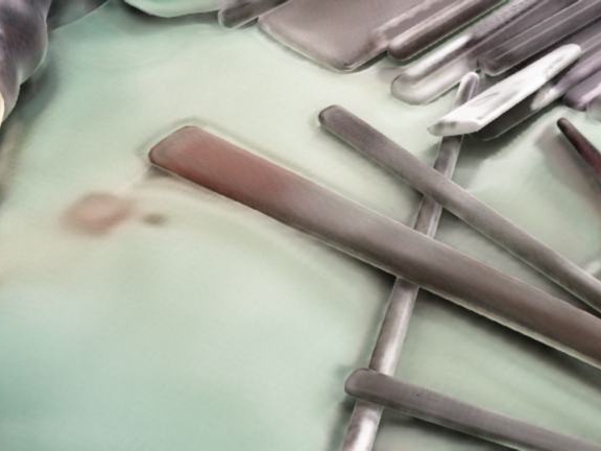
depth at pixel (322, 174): 0.39 m
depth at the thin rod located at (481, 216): 0.37 m
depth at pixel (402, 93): 0.41 m
